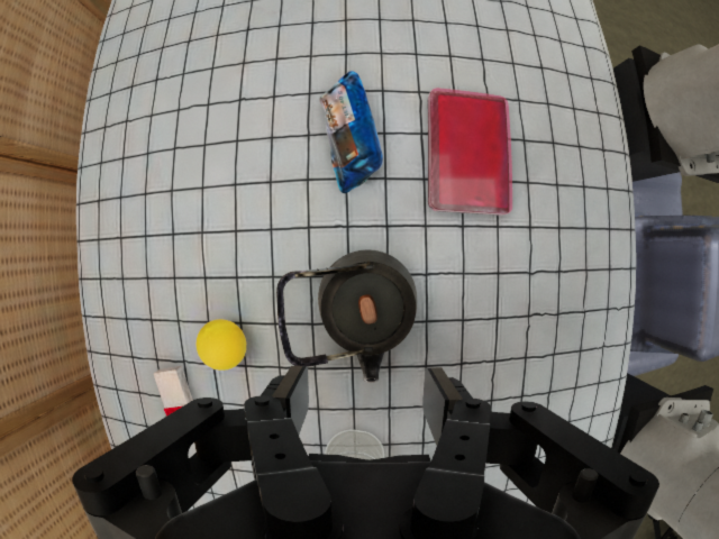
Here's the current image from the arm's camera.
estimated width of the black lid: 59 mm
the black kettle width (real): 114 mm
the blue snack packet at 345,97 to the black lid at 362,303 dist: 186 mm
